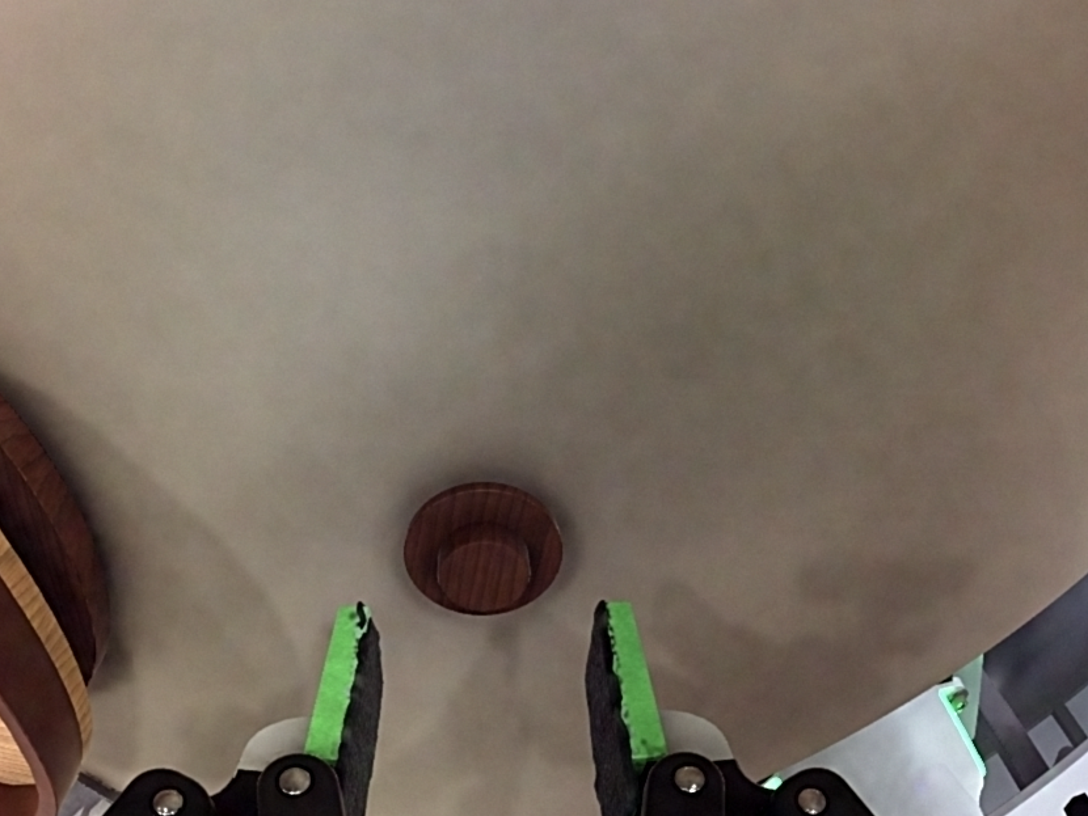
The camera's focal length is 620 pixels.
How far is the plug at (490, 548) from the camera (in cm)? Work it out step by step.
Real span ~ 3.9 cm
Opposite edges: (403, 548), (562, 548)
Apparent span = 562 - 403 = 159 px
Distance = focal length * real span / apparent span = 620 * 3.9 / 159 = 15.2 cm
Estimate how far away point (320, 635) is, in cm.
18.0
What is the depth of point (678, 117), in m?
0.112
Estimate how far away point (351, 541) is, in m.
0.162
